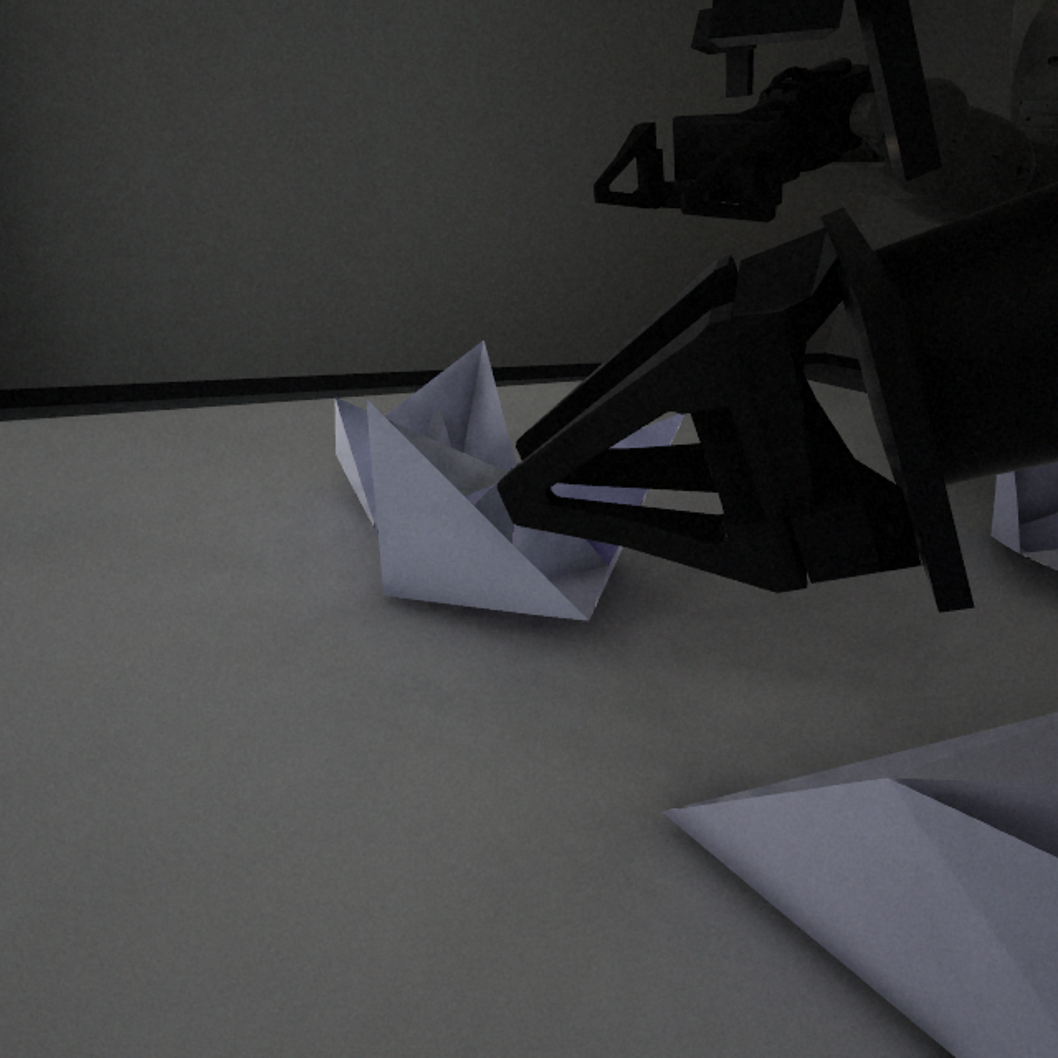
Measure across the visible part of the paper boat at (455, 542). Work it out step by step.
Real span ≈ 8.7 cm
Endpoints: (375, 497), (588, 619)
Span in pixels = √((588 − 375)² + (619 − 497)²) = 245 px
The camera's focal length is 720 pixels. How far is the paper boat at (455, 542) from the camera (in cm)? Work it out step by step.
Depth = focal length × real span ÷ span in pixels = 720 × 8.7 ÷ 245 = 25.6 cm
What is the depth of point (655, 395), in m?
0.165
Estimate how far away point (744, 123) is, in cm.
53.2
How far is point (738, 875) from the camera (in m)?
0.168
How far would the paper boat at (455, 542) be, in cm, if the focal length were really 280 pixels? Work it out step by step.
Depth = focal length × real span ÷ span in pixels = 280 × 8.7 ÷ 245 = 9.9 cm
